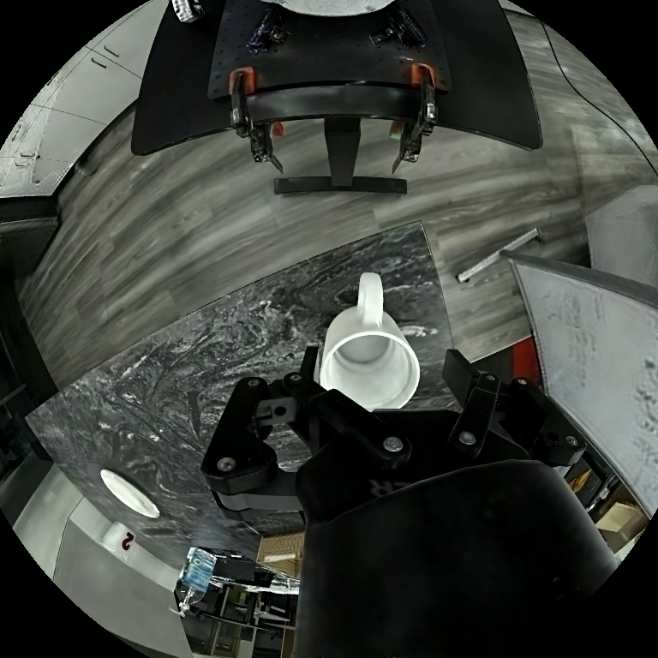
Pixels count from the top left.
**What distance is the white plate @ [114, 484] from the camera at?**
52.6 centimetres

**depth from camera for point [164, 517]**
56.5 centimetres

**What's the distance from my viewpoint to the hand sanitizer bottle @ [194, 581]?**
50.2 centimetres

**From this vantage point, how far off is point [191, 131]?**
23.2 centimetres

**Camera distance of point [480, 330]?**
133.0 centimetres

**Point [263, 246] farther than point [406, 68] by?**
103.9 centimetres

